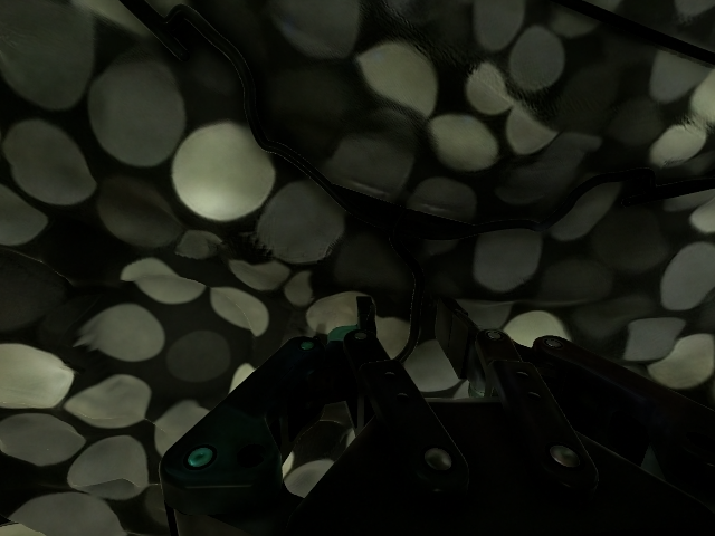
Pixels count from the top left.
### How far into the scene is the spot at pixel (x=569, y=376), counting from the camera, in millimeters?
Approximately 121 mm

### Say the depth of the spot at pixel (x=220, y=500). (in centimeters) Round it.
Approximately 7 cm

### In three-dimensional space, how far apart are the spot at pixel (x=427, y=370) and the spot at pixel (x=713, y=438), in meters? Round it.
Approximately 0.16 m

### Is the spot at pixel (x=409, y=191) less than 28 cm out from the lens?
Yes

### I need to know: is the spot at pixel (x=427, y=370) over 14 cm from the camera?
Yes

